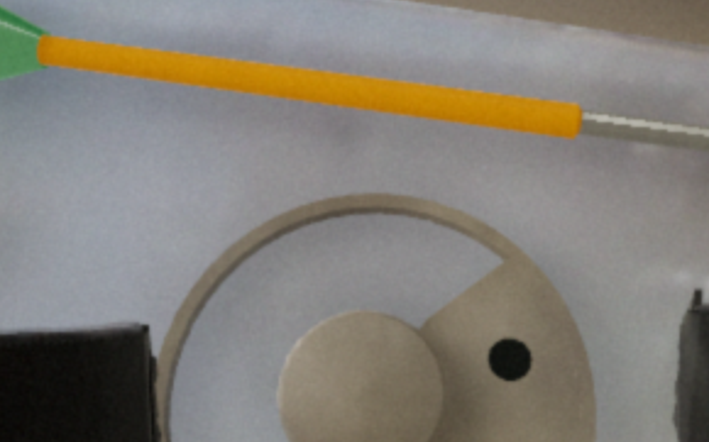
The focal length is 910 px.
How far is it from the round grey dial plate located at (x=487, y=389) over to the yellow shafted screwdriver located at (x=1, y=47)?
Somewhere around 12.5 cm.

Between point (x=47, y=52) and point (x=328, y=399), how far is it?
Approximately 9.7 cm.

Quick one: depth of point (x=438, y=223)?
The camera is 19.4 cm from point (x=438, y=223).

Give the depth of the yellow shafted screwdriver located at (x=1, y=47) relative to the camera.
About 19.6 cm.

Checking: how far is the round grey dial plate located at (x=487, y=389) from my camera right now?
Estimated at 17.9 cm.

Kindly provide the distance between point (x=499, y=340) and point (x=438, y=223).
Somewhere around 2.9 cm.

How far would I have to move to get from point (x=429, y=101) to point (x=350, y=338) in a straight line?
About 5.2 cm.

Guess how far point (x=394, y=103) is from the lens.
It's 19.1 cm away.

